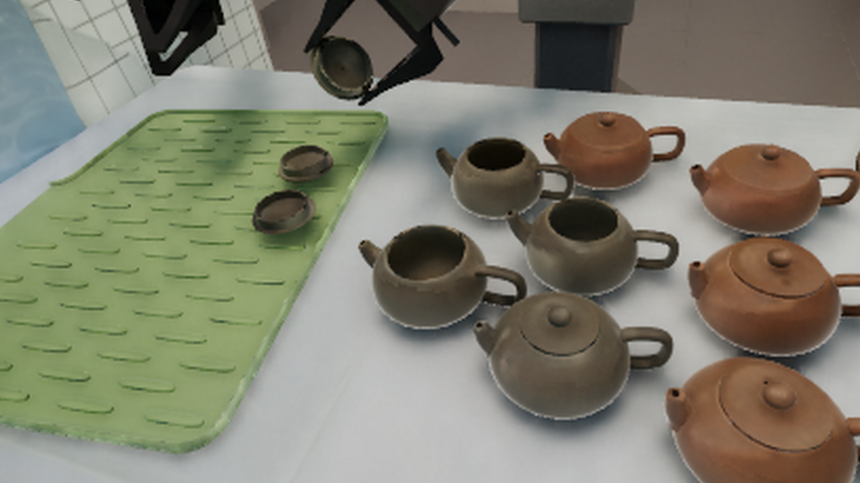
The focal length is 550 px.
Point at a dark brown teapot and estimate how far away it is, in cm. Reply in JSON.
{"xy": [597, 378], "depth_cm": 29.4}
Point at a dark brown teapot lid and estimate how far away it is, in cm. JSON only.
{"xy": [563, 321], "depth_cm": 30.2}
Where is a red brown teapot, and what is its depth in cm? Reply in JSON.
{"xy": [831, 467], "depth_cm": 24.6}
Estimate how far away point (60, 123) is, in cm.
64.7
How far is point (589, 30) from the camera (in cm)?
81.4
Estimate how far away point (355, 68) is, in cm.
49.0
